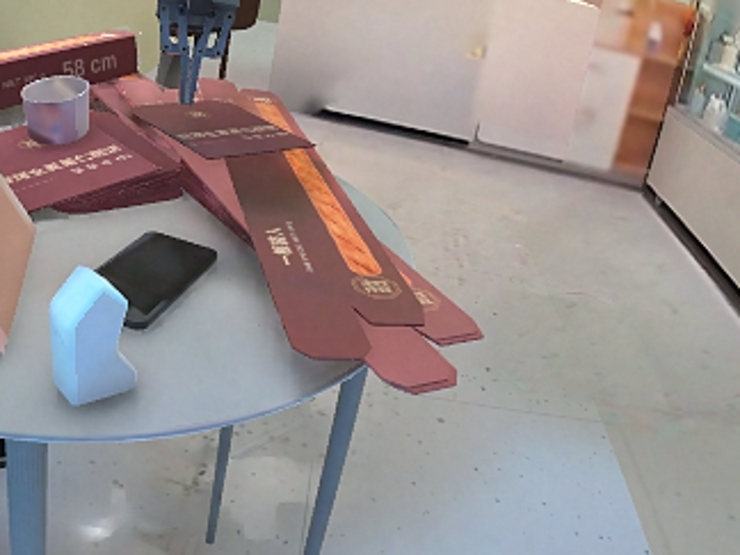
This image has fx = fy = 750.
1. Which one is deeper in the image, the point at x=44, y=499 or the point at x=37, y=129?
the point at x=37, y=129
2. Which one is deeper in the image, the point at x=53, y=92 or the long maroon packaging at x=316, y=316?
the point at x=53, y=92
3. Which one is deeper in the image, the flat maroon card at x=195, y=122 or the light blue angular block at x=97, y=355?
the flat maroon card
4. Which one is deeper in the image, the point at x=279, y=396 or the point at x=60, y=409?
the point at x=279, y=396
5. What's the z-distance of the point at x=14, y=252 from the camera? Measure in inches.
21.5 inches
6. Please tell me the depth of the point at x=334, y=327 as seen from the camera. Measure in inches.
20.4 inches
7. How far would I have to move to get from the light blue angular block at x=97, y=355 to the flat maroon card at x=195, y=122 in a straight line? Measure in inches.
20.0 inches
